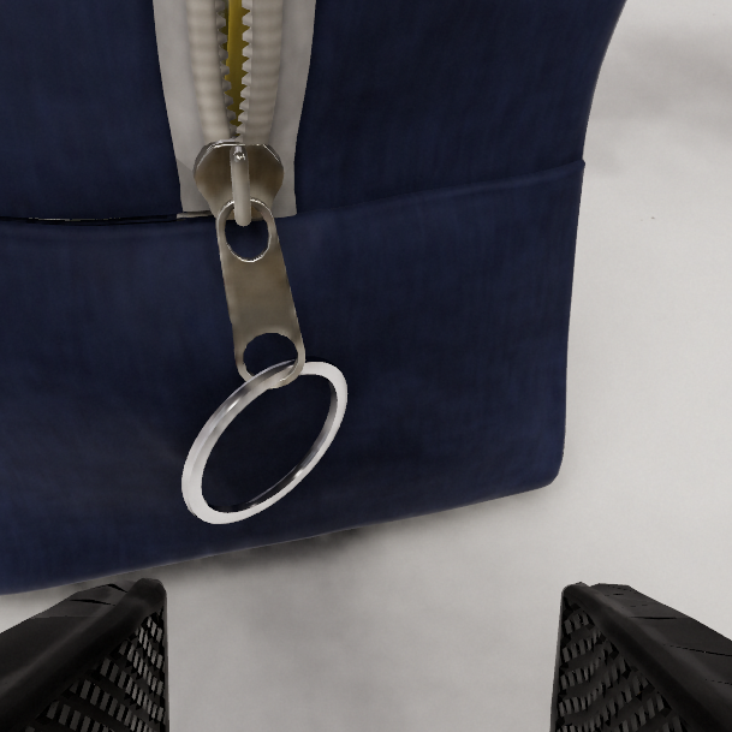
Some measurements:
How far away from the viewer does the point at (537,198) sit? 4.4 inches
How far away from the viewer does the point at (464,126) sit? 4.0 inches
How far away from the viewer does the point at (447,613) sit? 6.0 inches
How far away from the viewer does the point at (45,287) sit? 3.6 inches
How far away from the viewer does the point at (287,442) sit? 4.8 inches
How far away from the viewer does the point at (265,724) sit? 5.4 inches
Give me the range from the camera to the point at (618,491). 6.9 inches
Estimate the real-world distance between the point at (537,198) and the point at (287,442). 2.2 inches
